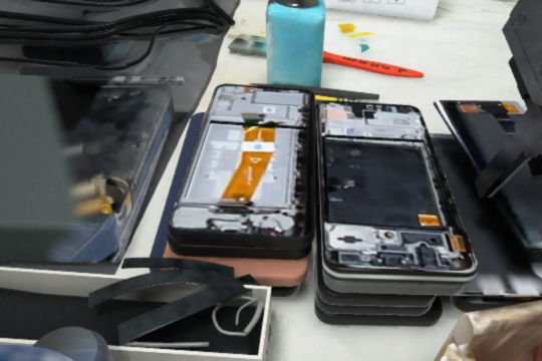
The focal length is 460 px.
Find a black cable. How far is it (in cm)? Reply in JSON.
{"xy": [97, 28], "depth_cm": 46.5}
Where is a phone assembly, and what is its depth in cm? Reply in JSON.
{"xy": [250, 151], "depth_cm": 27.9}
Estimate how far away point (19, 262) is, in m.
0.253
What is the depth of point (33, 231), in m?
0.238
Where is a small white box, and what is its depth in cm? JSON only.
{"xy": [190, 291], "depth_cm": 21.3}
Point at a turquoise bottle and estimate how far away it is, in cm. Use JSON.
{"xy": [297, 38], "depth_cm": 39.2}
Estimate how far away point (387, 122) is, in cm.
31.5
